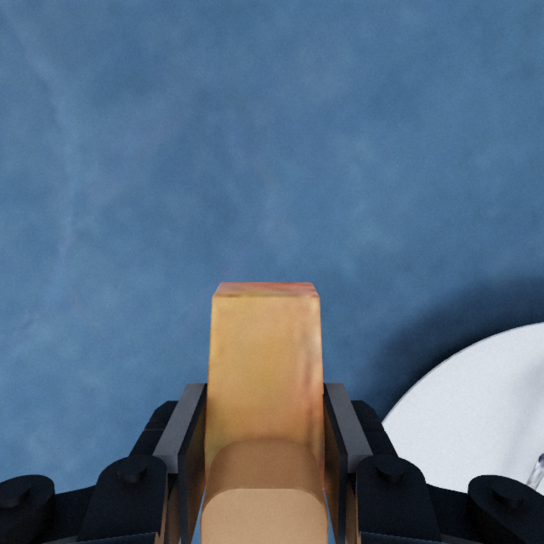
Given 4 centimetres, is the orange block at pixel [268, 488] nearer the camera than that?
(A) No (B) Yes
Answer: (A) No
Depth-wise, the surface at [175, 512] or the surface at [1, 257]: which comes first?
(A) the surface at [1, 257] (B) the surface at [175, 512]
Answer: (B) the surface at [175, 512]
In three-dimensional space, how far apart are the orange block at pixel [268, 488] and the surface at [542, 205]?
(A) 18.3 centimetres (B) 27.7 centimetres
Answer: (A) 18.3 centimetres
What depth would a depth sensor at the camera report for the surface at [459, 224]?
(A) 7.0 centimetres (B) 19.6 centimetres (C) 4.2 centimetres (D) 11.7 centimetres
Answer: (B) 19.6 centimetres
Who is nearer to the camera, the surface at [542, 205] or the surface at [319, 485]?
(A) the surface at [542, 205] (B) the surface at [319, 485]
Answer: (B) the surface at [319, 485]
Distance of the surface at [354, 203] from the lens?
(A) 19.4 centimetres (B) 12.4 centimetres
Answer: (A) 19.4 centimetres
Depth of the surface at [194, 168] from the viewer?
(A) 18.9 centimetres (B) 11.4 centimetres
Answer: (A) 18.9 centimetres
